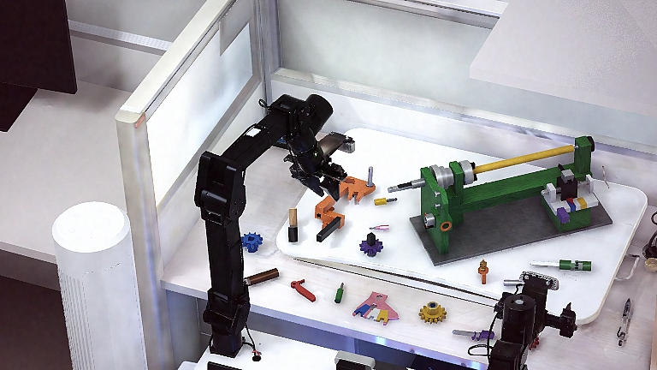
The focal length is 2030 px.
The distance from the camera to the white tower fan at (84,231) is 12.9 ft.
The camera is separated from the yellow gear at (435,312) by 13.9 ft.
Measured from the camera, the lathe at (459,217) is 14.3 ft away.
